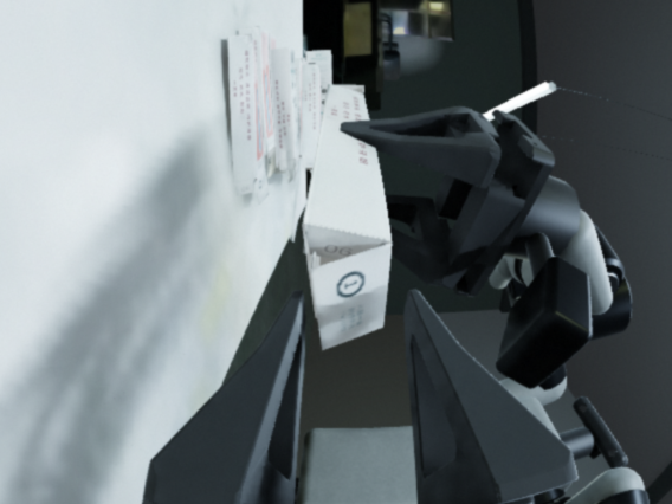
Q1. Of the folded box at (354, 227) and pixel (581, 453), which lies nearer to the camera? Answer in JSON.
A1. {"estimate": "folded box at (354, 227)"}

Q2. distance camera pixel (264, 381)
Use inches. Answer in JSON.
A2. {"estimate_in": 2.7}

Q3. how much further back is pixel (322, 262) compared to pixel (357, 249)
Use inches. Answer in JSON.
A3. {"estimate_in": 1.8}

